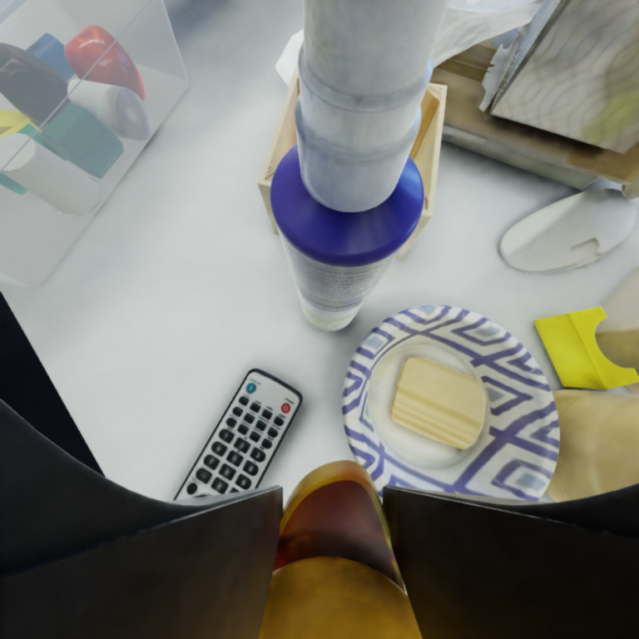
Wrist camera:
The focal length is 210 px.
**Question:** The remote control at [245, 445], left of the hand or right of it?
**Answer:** Left.

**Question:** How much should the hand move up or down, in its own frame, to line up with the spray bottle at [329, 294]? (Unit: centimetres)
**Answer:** Up: 7.8 cm.

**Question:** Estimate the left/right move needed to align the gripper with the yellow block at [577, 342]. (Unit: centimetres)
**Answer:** Right: 20.0 cm.

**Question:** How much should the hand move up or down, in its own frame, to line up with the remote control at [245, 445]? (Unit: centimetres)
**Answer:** Down: 3.2 cm.

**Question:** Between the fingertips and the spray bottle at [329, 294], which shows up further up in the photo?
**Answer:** The spray bottle at [329, 294].

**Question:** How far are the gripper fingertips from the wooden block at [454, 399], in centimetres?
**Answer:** Approx. 13.9 cm.

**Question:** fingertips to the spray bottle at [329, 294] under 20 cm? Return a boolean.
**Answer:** True

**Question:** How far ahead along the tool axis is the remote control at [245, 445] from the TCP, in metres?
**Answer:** Approx. 0.071 m.

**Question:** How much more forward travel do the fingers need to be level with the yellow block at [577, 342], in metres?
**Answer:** Approx. 0.091 m.

